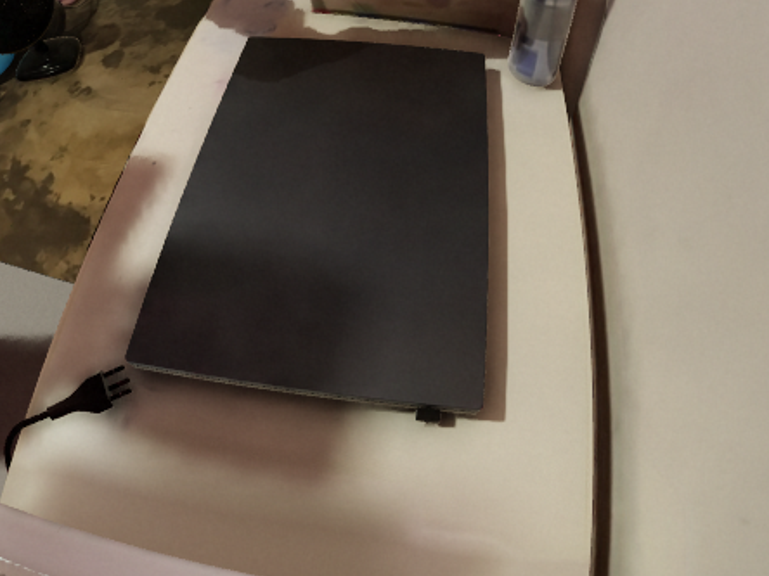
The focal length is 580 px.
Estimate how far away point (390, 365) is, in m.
0.376
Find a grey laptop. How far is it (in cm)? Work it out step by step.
Location: (364, 255)
Edges: (180, 200), (488, 235)
Apparent size = √((488 - 180)² + (235 - 200)²) = 310 px
Physical size ≈ 24.2 cm
Depth = focal length × physical size / apparent size = 580 × 24.2 / 310 = 45.3 cm
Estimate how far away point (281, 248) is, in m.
0.426
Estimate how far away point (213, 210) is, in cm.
44.7
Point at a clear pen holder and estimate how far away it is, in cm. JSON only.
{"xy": [536, 32], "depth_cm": 49.2}
